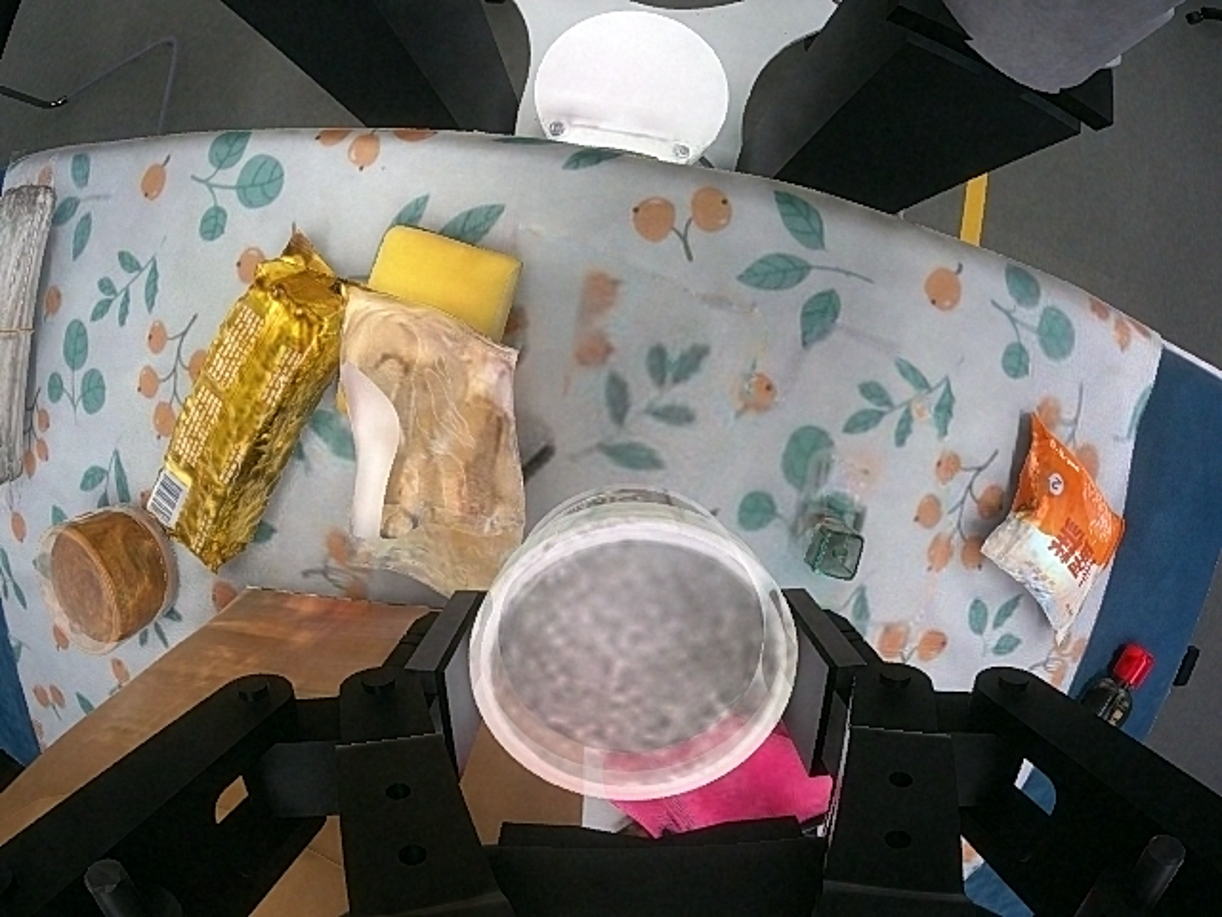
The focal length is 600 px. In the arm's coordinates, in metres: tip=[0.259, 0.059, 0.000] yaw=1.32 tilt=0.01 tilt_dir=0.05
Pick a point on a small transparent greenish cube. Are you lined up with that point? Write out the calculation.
Small transparent greenish cube: pixel (827, 560)
Going straight down, the gripper lands at: (628, 608)
Offset right in the picture ≈ 0.109 m
Offset up in the picture ≈ -0.045 m, after correcting for the viewing angle (in raw pixels, the point is above the landing spot)
Picture right, in the arm's axes = (cos(yaw), sin(yaw)) = (cos(1.32), sin(1.32)) = (0.248, 0.969)
Picture up, in the arm's axes = (-sin(yaw), cos(yaw)) = (-0.969, 0.248)
Move = offset right × picture right + offset up × picture up = 0.109 × (0.248, 0.969) + (-0.045) × (-0.969, 0.248) = (0.071, 0.094) m
Goal = tip + move = (0.259, 0.059) + (0.071, 0.094) = (0.330, 0.153) m
Distance to move = √(0.071² + 0.094²) = 0.118 m
Lined up (within 0.02 m)? 0.118 ≥ 0.02, so no
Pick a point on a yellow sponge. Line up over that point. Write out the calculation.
Yellow sponge: pixel (464, 266)
Going straight down, the gripper lands at: (628, 608)
Offset right in the picture ≈ -0.071 m
Offset up in the picture ≈ 0.100 m
Picture right, in the arm's axes = (cos(yaw), sin(yaw)) = (cos(1.32), sin(1.32)) = (0.248, 0.969)
Picture up, in the arm's axes = (-sin(yaw), cos(yaw)) = (-0.969, 0.248)
Move = offset right × picture right + offset up × picture up = -0.071 × (0.248, 0.969) + 0.100 × (-0.969, 0.248) = (-0.115, -0.044) m
Goal = tip + move = (0.259, 0.059) + (-0.115, -0.044) = (0.144, 0.015) m
Distance to move = √((-0.115)² + (-0.044)²) = 0.123 m
Lined up before moving (within 0.02 m)? 0.123 ≥ 0.02, so no
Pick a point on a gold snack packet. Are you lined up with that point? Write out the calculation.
Gold snack packet: pixel (231, 449)
Going straight down, the gripper lands at: (628, 608)
Offset right in the picture ≈ -0.190 m
Offset up in the picture ≈ 0.019 m
Picture right, in the arm's axes = (cos(yaw), sin(yaw)) = (cos(1.32), sin(1.32)) = (0.248, 0.969)
Picture up, in the arm's axes = (-sin(yaw), cos(yaw)) = (-0.969, 0.248)
Move = offset right × picture right + offset up × picture up = -0.190 × (0.248, 0.969) + 0.019 × (-0.969, 0.248) = (-0.066, -0.179) m
Goal = tip + move = (0.259, 0.059) + (-0.066, -0.179) = (0.193, -0.120) m
Distance to move = √((-0.066)² + (-0.179)²) = 0.191 m
Lined up (within 0.02 m)? 0.191 ≥ 0.02, so no
